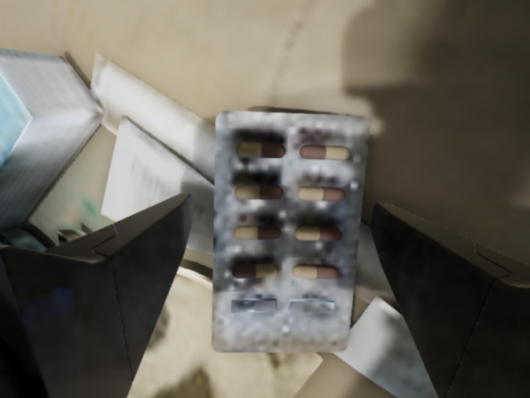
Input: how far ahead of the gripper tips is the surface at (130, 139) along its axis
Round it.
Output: About 2 inches.
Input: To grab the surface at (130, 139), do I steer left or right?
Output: left
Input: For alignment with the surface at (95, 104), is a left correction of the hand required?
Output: Yes
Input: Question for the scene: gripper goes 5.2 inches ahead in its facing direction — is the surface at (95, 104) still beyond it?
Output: No
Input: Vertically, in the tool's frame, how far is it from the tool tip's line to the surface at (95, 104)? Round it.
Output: Jog 1 inch up.
